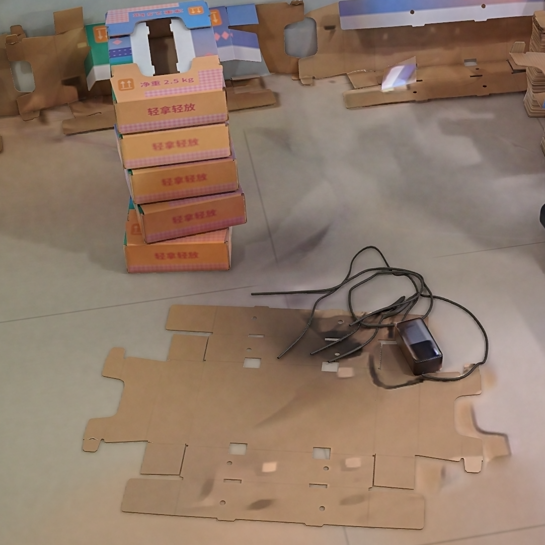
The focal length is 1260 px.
Operator: I want to know how far the black power adapter @ (417, 332) is from the camera. (Unit: m)
Robot: 2.78 m
Operator: Measure how far the flattened cardboard box @ (320, 416) and the black power adapter @ (417, 332) are from each other. (Unit: m)
Robot: 0.30 m
Operator: What's the distance to the flattened cardboard box @ (320, 416) from the camera position? (Unit: m)
Robot: 2.67 m
Operator: distance from camera to the black cables @ (403, 271)? (Unit: m)
Robot: 2.99 m
Operator: What's the depth to the spot at pixel (109, 282)? (Unit: m)
Robot: 3.02 m
Operator: I want the one farther from the camera, the spot at pixel (22, 21) or the spot at pixel (287, 326).
Robot: the spot at pixel (22, 21)
Operator: What's nearer the camera in this picture, the spot at pixel (179, 308) or the spot at pixel (179, 486)?
Robot: the spot at pixel (179, 486)
Operator: Checking: how far is the spot at pixel (85, 64) from my camera right now? (Unit: m)
Robot: 3.47 m
